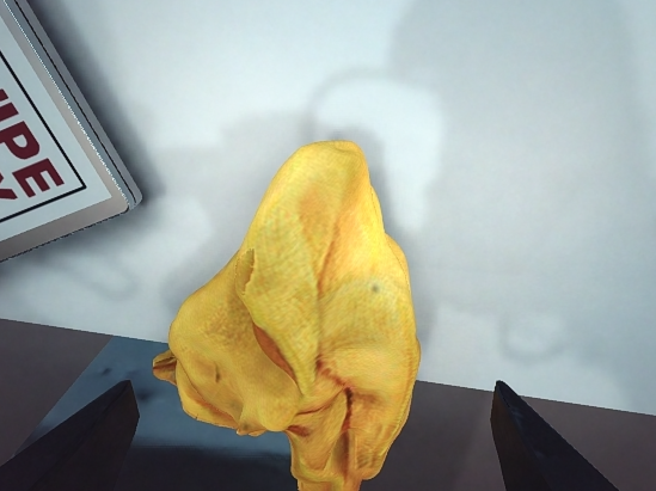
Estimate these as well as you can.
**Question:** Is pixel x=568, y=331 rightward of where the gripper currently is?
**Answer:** Yes

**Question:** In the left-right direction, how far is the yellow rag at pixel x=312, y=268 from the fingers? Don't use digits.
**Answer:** Three millimetres left

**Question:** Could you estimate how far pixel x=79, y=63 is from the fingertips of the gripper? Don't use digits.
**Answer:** One hundred fifty-nine millimetres

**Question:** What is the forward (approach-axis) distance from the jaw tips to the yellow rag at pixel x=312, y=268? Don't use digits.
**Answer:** Forty-two millimetres

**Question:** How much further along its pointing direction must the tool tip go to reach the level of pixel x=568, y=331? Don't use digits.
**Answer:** Ninety millimetres

